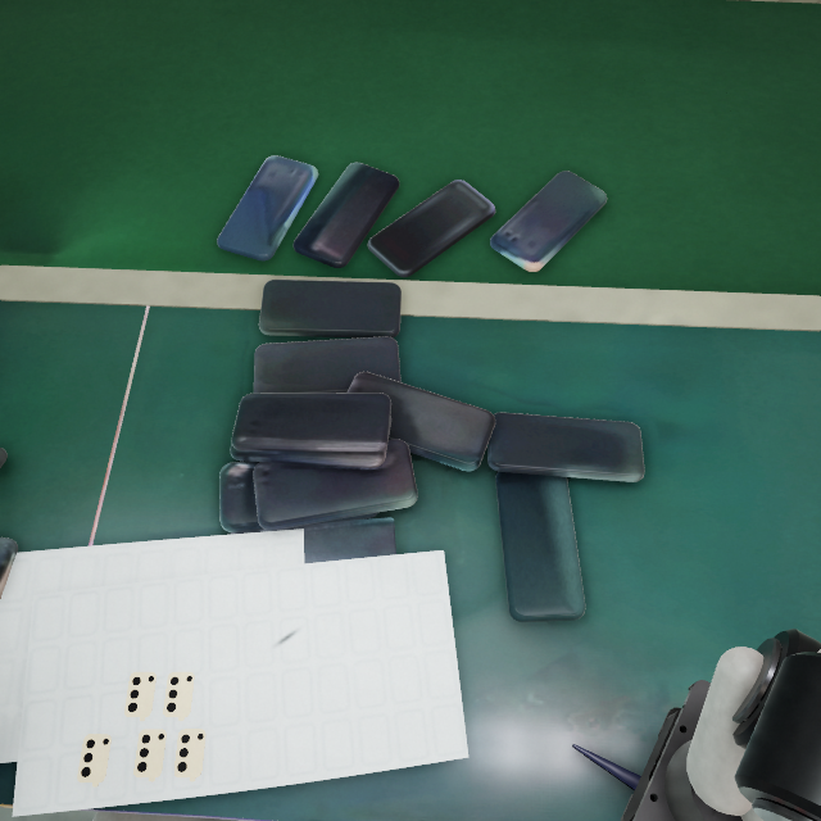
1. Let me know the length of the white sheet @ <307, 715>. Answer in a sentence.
The estimate for the length of the white sheet @ <307, 715> is 29.4 cm.
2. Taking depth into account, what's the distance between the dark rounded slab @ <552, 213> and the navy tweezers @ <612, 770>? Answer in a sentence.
The dark rounded slab @ <552, 213> and the navy tweezers @ <612, 770> sit about 47.3 cm from each other.
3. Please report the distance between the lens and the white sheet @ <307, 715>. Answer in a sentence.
In camera coordinates, the white sheet @ <307, 715> has a depth of 56.1 cm.
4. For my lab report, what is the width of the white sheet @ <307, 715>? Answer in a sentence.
For the white sheet @ <307, 715>, the width is 14.7 cm.
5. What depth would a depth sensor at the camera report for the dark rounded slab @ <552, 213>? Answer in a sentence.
The dark rounded slab @ <552, 213> lies at roughly 77.1 cm from the camera.
